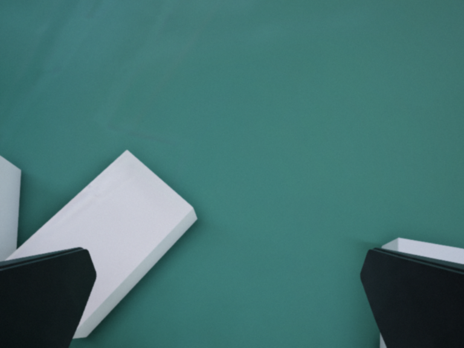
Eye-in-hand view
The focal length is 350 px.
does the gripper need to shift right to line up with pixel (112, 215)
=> no
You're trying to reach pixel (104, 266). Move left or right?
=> left
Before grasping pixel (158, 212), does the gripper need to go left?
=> yes
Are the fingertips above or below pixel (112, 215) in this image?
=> below
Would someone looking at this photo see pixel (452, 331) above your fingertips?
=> no
